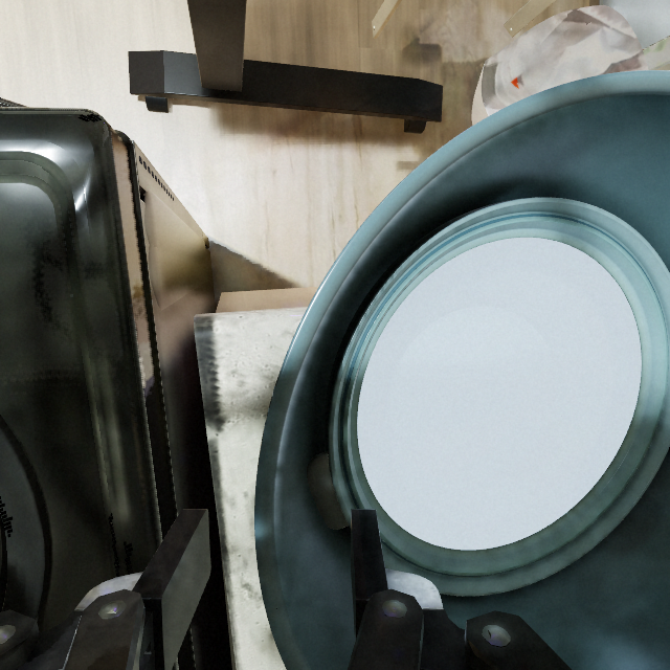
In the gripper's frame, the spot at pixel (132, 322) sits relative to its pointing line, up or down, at 6 cm up.
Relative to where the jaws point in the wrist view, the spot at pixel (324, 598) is 6 cm down.
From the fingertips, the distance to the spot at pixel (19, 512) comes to 13 cm.
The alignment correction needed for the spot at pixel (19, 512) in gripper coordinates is 12 cm left and 2 cm down.
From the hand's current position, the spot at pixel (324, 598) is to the right.
